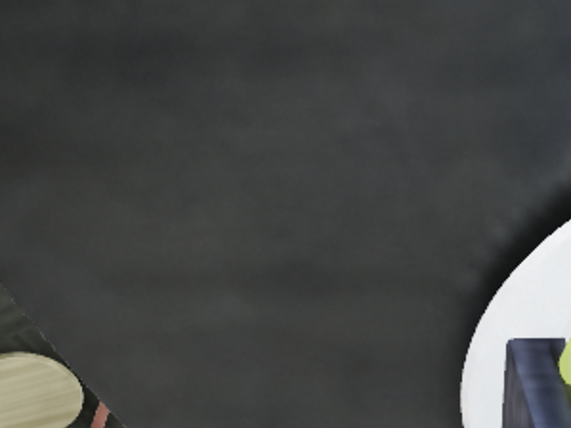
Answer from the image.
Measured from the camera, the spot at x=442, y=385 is 42 centimetres away.
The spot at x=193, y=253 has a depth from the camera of 39 centimetres.
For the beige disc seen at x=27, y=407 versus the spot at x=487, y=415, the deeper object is the beige disc seen at x=27, y=407.
